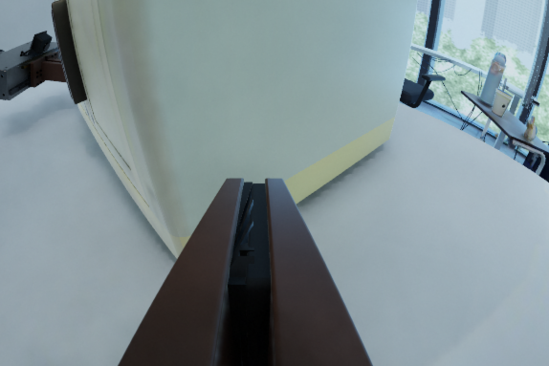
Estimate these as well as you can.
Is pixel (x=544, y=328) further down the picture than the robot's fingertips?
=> yes
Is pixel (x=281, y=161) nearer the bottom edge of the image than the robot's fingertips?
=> no
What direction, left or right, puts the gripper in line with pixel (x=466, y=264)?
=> right
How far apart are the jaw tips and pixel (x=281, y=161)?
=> ~51 mm
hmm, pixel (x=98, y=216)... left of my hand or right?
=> left
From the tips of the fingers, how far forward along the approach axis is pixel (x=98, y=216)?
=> ~71 mm
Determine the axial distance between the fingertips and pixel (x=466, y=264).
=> ~34 mm
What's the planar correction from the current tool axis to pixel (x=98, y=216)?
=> left by 101 mm / down by 33 mm
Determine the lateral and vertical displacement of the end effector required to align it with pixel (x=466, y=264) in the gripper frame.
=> right by 120 mm / down by 46 mm
